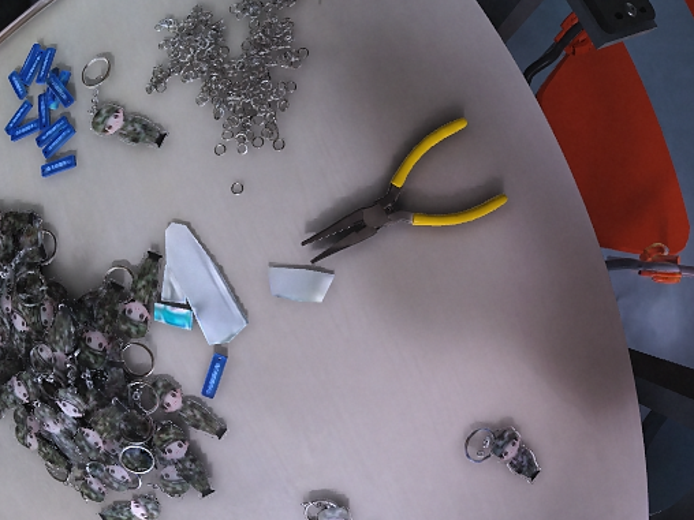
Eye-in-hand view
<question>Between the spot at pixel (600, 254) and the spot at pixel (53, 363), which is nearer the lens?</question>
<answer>The spot at pixel (53, 363)</answer>
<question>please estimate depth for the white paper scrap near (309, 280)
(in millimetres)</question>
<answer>~243 millimetres</answer>
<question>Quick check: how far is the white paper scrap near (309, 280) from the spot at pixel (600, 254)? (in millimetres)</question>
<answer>~205 millimetres</answer>
